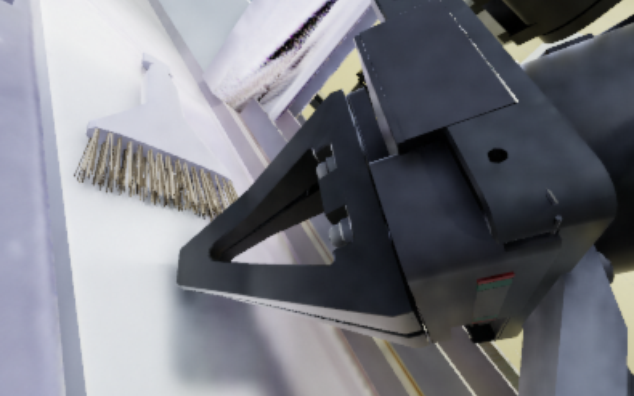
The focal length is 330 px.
The brush at pixel (158,130) and the spot at pixel (77,130) differ in depth, and the closer of them is the spot at pixel (77,130).
The spot at pixel (84,82) and the spot at pixel (361,5) differ in depth, and the closer of them is the spot at pixel (84,82).
The spot at pixel (170,204) and the spot at pixel (191,4) differ in depth, and the closer of them is the spot at pixel (170,204).
The distance between the lens and the spot at pixel (113,294) is 96 mm.
The spot at pixel (360,215) sits 81 mm from the camera.
